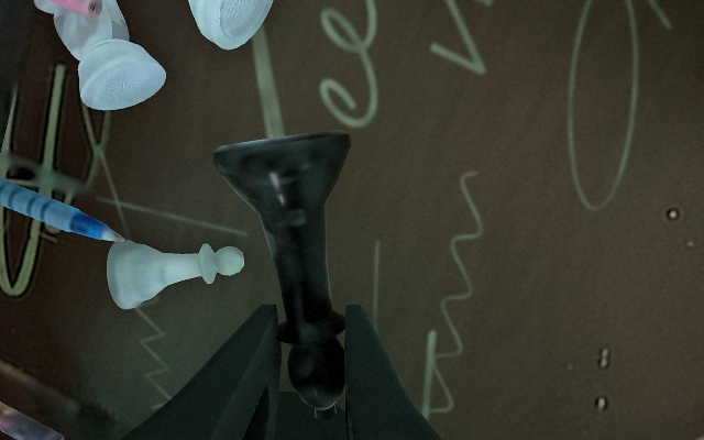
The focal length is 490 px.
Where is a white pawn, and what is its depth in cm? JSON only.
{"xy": [139, 276], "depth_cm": 14.4}
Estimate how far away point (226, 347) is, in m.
0.075
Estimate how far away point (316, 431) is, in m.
0.148
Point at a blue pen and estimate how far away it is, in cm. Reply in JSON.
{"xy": [11, 190], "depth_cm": 14.2}
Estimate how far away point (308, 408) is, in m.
0.154
